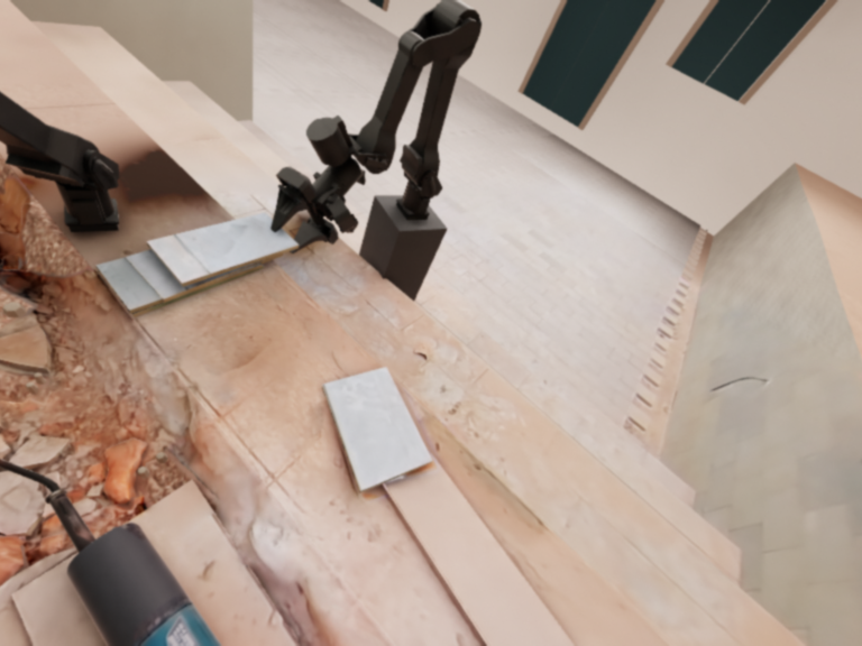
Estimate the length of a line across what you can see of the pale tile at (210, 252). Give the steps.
Actual size ≈ 19.7 cm
Edges: (163, 264), (287, 233)
Apparent size = √((287 - 163)² + (264 - 233)²) = 128 px
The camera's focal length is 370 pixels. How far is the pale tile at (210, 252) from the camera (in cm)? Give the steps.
Depth = focal length · actual size / apparent size = 370 · 19.7 / 128 = 56.9 cm
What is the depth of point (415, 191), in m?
0.848
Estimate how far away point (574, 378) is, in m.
1.862
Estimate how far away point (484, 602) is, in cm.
40.7
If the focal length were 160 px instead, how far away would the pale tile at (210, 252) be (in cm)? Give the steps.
Depth = focal length · actual size / apparent size = 160 · 19.7 / 128 = 24.6 cm
